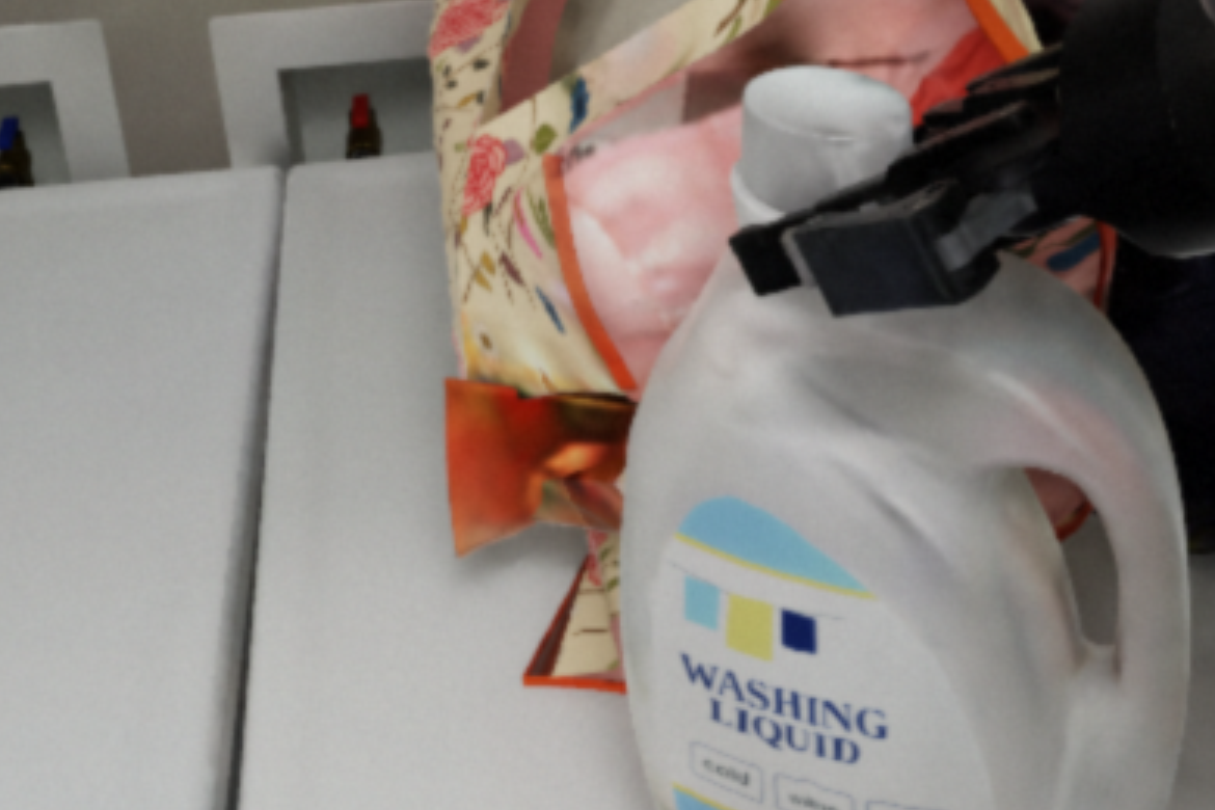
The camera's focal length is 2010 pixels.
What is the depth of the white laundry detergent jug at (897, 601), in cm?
63.5
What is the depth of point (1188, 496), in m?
0.85
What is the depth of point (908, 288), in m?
0.53
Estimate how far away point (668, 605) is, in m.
0.67
